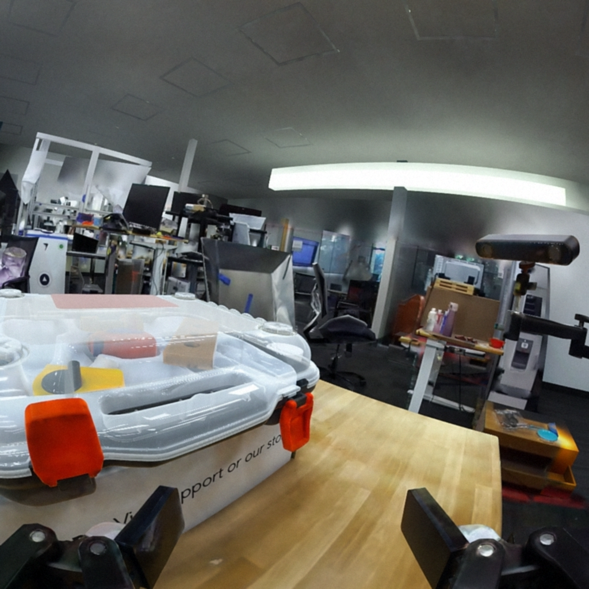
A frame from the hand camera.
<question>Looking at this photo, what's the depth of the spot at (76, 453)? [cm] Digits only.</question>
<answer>7.8</answer>
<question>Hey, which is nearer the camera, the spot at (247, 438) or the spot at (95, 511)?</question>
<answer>spot at (95, 511)</answer>
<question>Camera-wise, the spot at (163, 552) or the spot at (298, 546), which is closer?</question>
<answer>spot at (163, 552)</answer>
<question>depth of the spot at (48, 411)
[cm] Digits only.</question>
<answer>7.0</answer>
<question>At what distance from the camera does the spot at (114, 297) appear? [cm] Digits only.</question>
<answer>25.7</answer>
